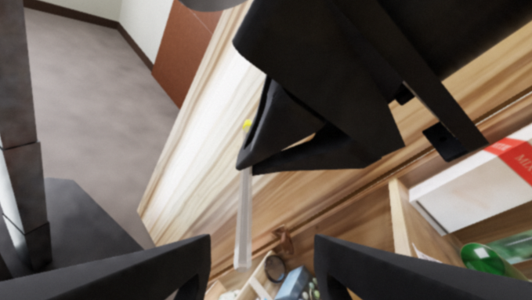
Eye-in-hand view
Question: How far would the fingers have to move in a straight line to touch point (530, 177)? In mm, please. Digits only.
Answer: 353

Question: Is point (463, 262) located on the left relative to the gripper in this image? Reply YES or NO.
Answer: NO

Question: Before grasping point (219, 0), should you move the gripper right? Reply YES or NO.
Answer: NO

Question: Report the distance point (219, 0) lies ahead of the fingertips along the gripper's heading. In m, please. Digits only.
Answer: 0.221

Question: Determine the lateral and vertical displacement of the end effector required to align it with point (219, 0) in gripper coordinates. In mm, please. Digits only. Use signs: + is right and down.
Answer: (-59, -235)

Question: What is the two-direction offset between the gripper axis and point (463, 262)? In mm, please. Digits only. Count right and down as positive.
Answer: (274, 126)

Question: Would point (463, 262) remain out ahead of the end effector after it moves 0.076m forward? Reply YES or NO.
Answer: YES

